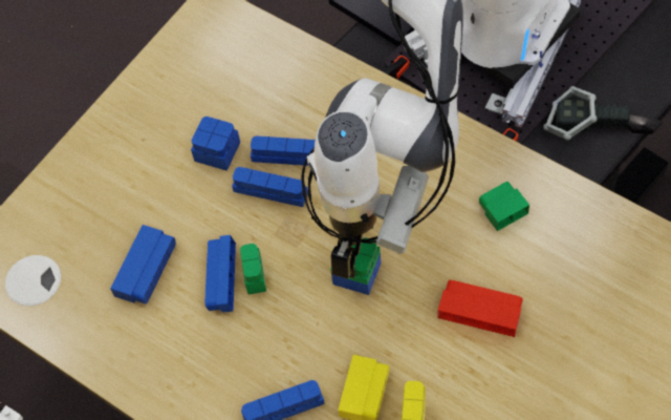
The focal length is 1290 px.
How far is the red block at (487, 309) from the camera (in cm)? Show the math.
Actual size ≈ 12.7 cm
Endpoints: (441, 298), (519, 317)
Size in pixels = √((519 - 441)² + (317 - 298)²) = 80 px
Depth = focal length × actual size / size in pixels = 1290 × 12.7 / 80 = 204.8 cm
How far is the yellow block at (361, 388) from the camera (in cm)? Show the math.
Actual size ≈ 6.1 cm
Endpoints: (345, 384), (383, 395)
Size in pixels = √((383 - 345)² + (395 - 384)²) = 40 px
Depth = focal length × actual size / size in pixels = 1290 × 6.1 / 40 = 196.7 cm
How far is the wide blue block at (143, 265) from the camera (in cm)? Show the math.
Actual size ≈ 13.1 cm
Endpoints: (126, 300), (161, 230)
Size in pixels = √((161 - 126)² + (300 - 230)²) = 78 px
Depth = focal length × actual size / size in pixels = 1290 × 13.1 / 78 = 216.7 cm
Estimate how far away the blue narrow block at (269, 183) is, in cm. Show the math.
Actual size ≈ 4.7 cm
Endpoints: (266, 199), (272, 173)
Size in pixels = √((272 - 266)² + (199 - 173)²) = 27 px
Depth = focal length × actual size / size in pixels = 1290 × 4.7 / 27 = 224.6 cm
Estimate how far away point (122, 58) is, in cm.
334.4
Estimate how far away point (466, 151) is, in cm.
221.7
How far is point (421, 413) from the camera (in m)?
1.90
